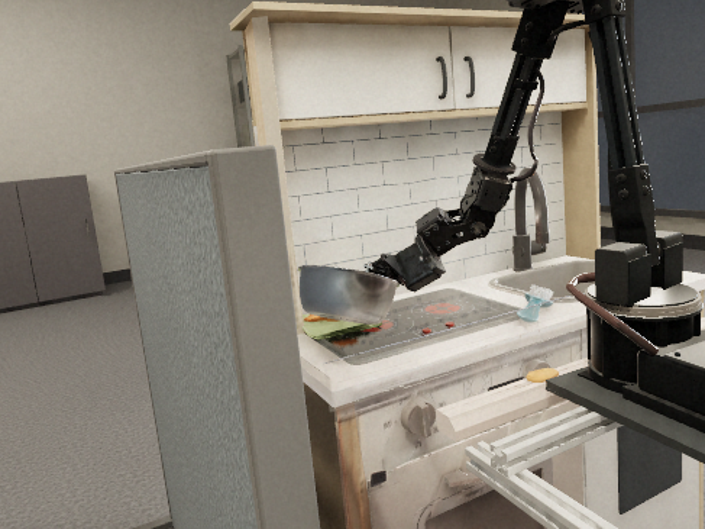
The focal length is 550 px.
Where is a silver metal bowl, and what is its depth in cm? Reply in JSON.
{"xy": [335, 300], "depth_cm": 59.4}
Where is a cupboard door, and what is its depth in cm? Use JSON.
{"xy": [309, 61], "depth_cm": 75.1}
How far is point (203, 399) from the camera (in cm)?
56.8
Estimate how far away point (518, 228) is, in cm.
99.7
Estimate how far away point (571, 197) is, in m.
1.070
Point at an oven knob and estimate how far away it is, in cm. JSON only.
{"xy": [414, 410], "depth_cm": 61.7}
